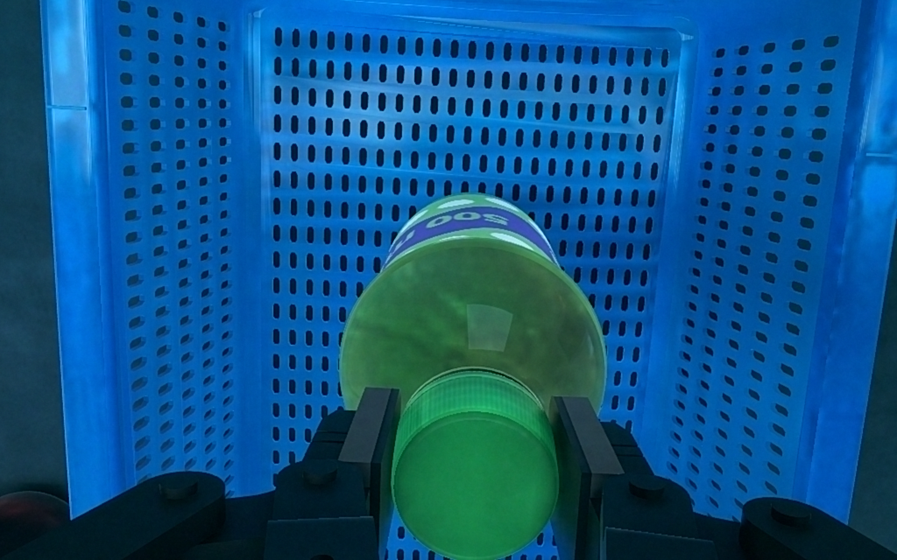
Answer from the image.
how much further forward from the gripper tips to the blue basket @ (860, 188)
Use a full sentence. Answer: The gripper's remaining advance to be level with the blue basket is 11.3cm.
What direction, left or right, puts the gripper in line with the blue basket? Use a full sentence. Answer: Relative to the end effector, the blue basket falls on the right.
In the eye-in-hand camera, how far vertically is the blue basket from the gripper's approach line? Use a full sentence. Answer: Looking through the wrist camera, the vertical separation between the gripper's forward line and the blue basket is 3.9cm up.
